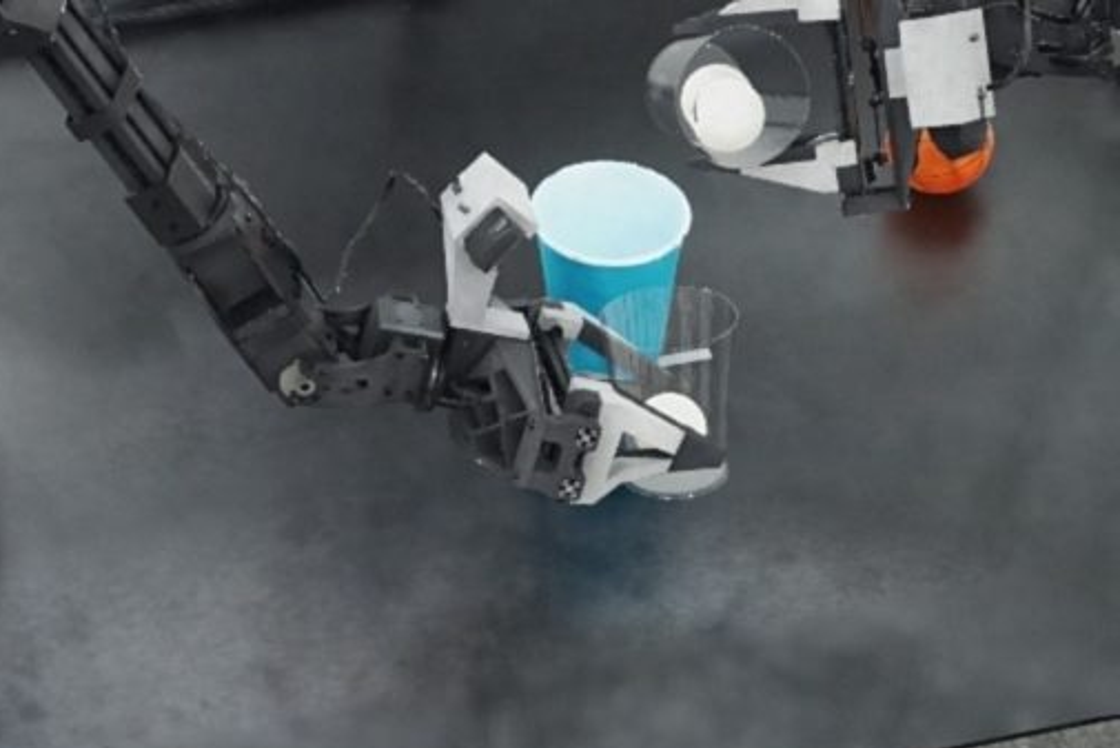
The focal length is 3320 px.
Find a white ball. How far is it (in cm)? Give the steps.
Location: (724, 118)
Endpoints: (692, 114), (764, 114)
Size in pixels = 764 − 692 = 72 px
Physical size ≈ 3.9 cm
Distance from the camera = focal length × physical size ÷ size in pixels = 3320 × 3.9 ÷ 72 = 179.8 cm
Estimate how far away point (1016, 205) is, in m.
2.046
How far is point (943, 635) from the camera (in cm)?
178.4
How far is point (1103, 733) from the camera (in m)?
2.712
